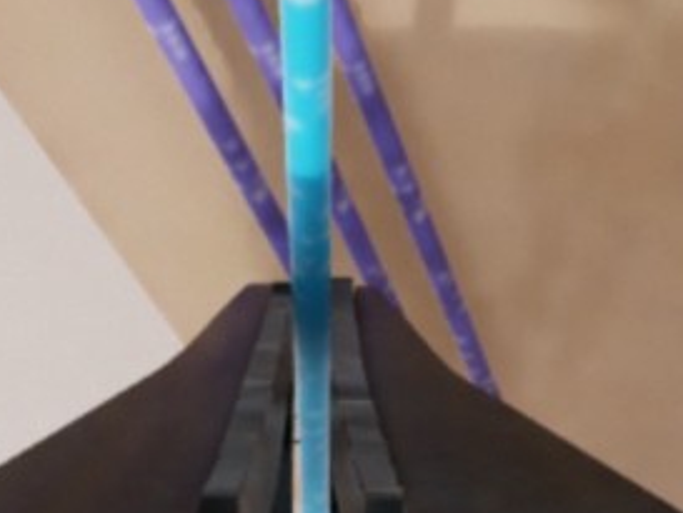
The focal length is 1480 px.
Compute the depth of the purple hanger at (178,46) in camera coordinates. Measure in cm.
15.8 cm
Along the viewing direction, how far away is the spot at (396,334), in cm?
13.8 cm
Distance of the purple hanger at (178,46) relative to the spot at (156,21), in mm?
5 mm
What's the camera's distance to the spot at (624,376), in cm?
24.3 cm
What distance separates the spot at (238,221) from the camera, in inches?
8.0 in
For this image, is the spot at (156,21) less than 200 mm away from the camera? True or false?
true
